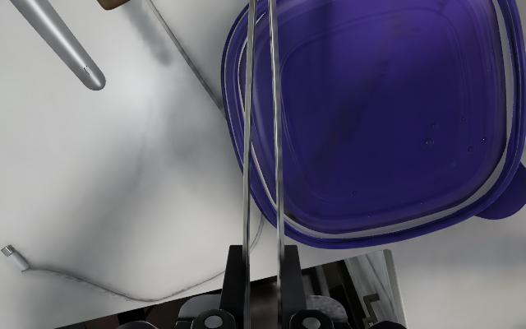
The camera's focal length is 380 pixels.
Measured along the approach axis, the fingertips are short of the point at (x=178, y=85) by 146mm.
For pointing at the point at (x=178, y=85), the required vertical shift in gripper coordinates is up.
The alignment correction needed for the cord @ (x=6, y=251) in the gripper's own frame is 204mm to the left and 78mm down.
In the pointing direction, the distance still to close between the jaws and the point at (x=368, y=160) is 96mm.
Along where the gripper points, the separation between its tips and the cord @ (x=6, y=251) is 136mm.
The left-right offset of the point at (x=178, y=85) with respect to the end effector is 60mm to the left.
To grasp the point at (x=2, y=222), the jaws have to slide left.
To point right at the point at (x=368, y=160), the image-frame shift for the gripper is up.
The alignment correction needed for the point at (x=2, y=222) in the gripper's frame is 205mm to the left and 56mm down.
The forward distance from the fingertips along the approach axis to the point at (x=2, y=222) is 141mm.
